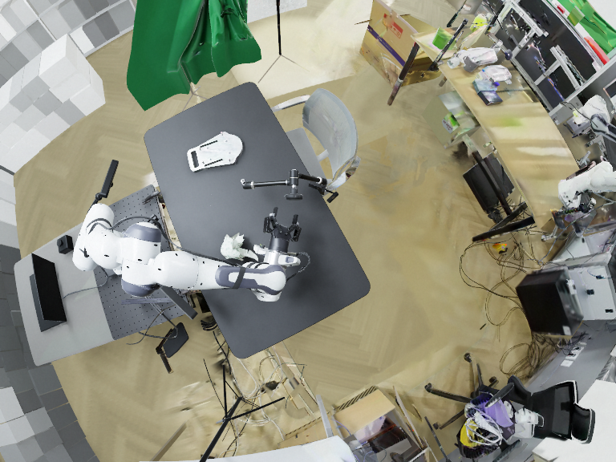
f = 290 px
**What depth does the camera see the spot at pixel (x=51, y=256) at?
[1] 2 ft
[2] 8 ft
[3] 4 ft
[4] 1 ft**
[3] 4 ft

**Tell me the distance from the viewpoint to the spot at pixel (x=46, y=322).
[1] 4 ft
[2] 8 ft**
[1] 4 ft

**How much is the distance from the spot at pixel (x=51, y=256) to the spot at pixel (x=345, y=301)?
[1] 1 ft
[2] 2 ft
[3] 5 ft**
[3] 5 ft

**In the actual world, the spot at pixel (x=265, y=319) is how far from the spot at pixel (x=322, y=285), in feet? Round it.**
1 ft.

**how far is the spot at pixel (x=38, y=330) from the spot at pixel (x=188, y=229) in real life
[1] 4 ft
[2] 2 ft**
[1] 4 ft

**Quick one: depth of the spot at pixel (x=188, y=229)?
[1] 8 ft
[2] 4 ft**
[2] 4 ft

